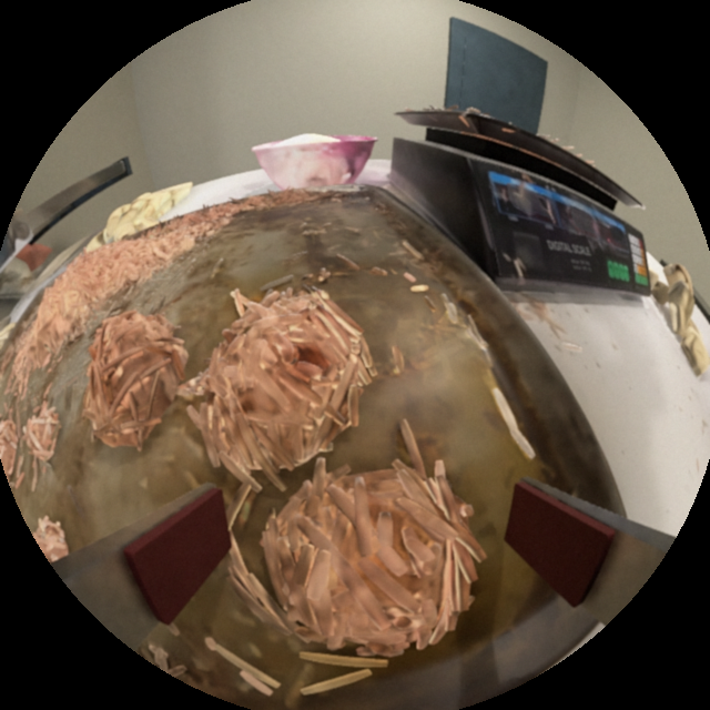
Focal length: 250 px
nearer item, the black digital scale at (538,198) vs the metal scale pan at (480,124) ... the metal scale pan
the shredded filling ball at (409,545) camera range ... 0.046 m
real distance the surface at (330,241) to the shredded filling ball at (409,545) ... 0.206 m
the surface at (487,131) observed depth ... 0.126 m
